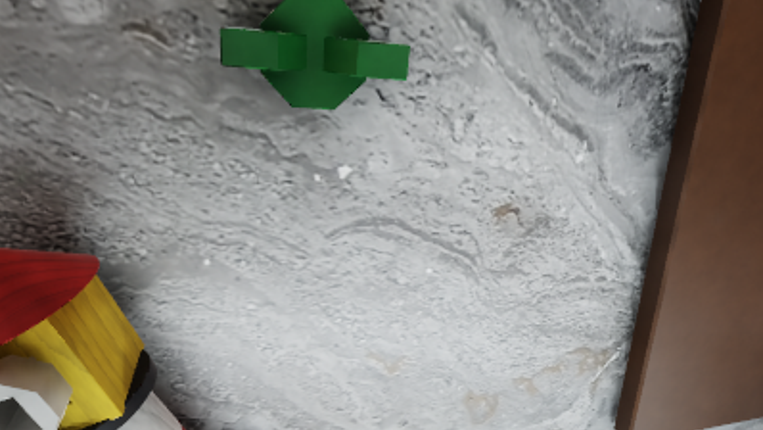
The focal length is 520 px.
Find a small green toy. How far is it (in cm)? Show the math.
Position in the image: (328, 54)
Endpoints: (220, 41), (407, 60)
Apparent size = √((407 − 220)² + (60 − 41)²) = 188 px
Real size ≈ 3.8 cm
Depth = focal length × real size ÷ apparent size = 520 × 3.8 ÷ 188 = 10.5 cm
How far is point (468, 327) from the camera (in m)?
0.176
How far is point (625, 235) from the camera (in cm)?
17.3
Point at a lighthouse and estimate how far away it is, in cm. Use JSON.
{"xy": [52, 392], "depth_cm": 10.6}
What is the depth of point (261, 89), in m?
0.131
